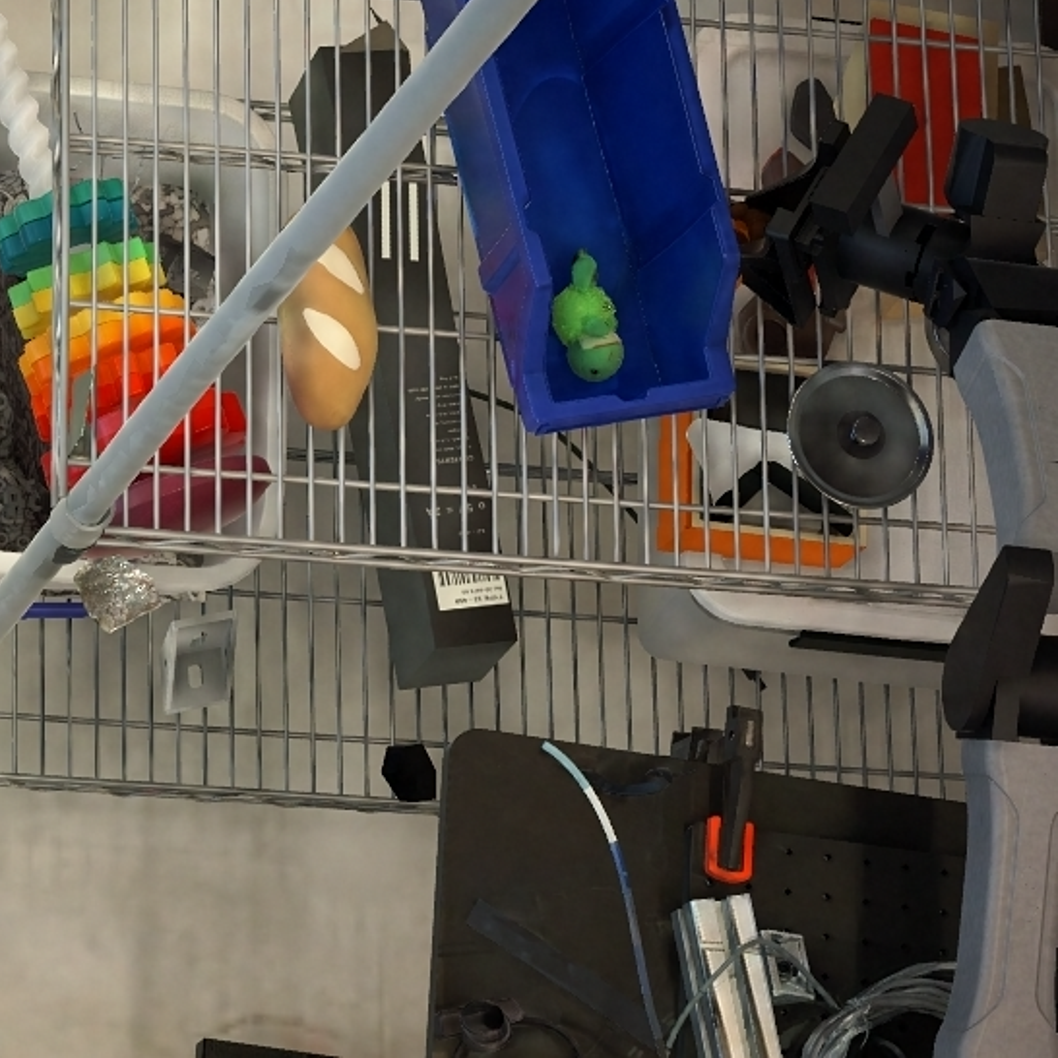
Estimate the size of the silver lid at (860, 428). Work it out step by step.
Real size ≈ 9.8 cm
Edge pixels: (860, 362), (860, 509)
Apparent size = 509 - 362 = 147 px
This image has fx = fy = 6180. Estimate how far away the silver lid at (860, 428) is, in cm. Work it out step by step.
Distance = focal length × real size / apparent size = 6180 × 9.8 / 147 = 412.0 cm
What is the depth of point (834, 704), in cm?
455.2
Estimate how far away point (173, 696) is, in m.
4.425
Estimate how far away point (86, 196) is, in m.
4.278
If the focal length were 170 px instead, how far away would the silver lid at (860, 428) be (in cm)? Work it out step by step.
Distance = focal length × real size / apparent size = 170 × 9.8 / 147 = 11.3 cm
